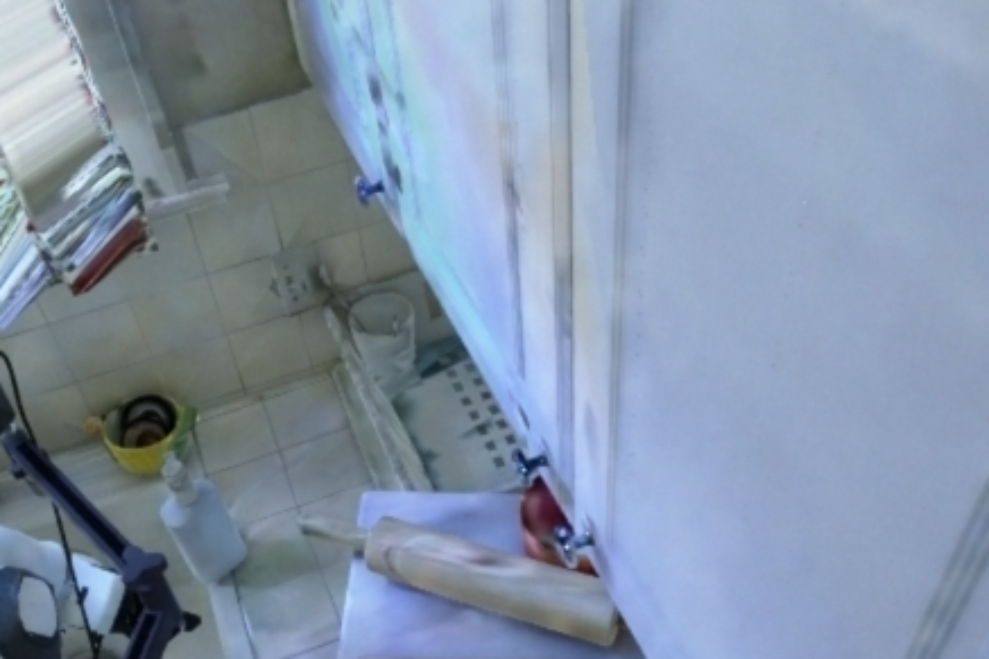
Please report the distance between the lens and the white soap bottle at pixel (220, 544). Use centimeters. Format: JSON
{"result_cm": 134.1}

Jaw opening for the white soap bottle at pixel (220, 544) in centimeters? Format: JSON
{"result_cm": 7.3}

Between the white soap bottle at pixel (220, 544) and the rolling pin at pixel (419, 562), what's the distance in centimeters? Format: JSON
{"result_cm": 39.0}

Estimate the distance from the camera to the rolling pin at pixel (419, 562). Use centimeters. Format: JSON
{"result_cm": 104.7}

